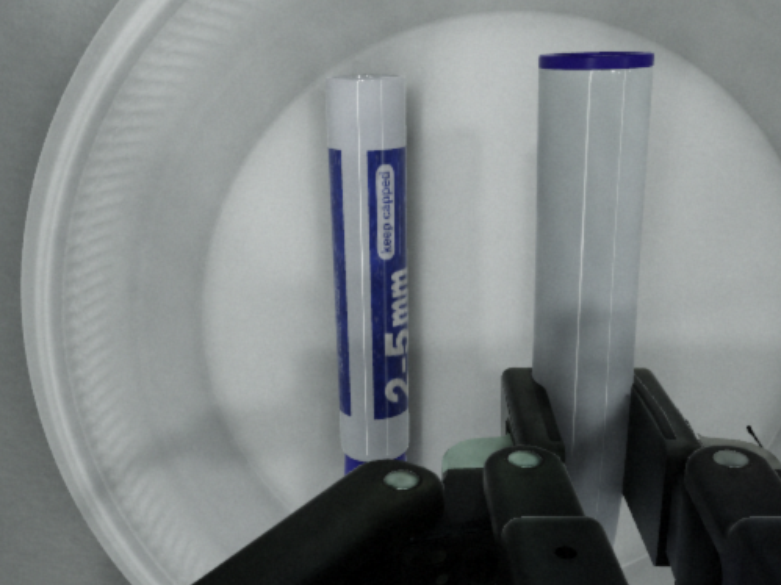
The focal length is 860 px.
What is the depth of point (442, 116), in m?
0.202
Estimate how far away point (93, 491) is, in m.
0.208
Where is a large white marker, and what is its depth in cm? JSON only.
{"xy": [589, 104], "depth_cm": 13.7}
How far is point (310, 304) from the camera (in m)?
0.217
